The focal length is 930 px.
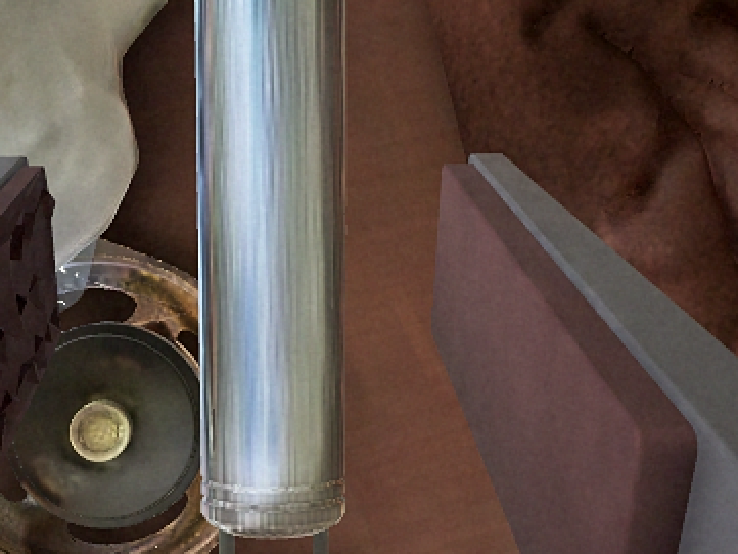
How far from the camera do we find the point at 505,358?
72mm

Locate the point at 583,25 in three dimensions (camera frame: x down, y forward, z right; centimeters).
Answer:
(-5.9, 22.9, 5.0)

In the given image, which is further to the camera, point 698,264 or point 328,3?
point 698,264

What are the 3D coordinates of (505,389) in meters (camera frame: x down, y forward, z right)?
(0.009, 0.072, 0.010)

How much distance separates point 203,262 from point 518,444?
49mm

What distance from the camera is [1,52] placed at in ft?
0.62

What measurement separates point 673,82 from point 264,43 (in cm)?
15.7

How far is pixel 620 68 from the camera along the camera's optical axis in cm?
22.7

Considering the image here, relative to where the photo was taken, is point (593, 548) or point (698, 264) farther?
point (698, 264)

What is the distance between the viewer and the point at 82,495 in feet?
0.68

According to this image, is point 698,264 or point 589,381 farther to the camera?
point 698,264

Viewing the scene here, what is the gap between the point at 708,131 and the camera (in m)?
0.23

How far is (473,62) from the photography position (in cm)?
23.3

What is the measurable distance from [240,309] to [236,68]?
27 mm

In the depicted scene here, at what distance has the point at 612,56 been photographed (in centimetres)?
22.8

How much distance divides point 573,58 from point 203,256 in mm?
145

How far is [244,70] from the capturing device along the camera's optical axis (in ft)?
0.34
